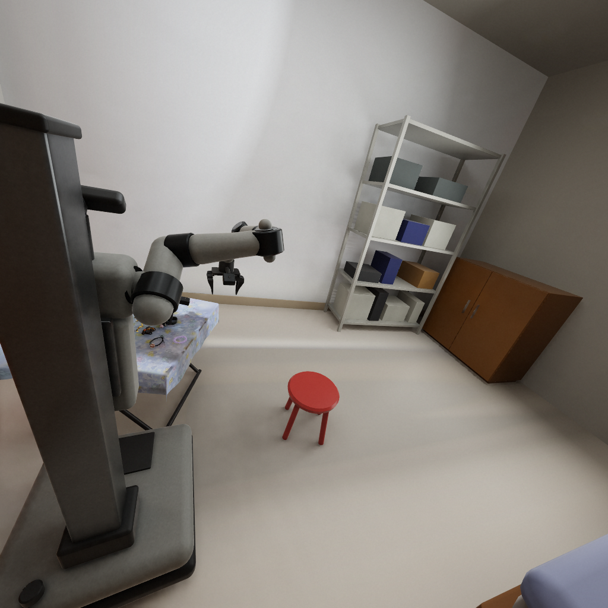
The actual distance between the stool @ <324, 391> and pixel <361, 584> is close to 689 mm.
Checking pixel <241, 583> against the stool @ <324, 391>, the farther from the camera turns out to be the stool @ <324, 391>.
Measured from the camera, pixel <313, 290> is 2707 mm away.
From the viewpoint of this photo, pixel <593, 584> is 581 mm away.
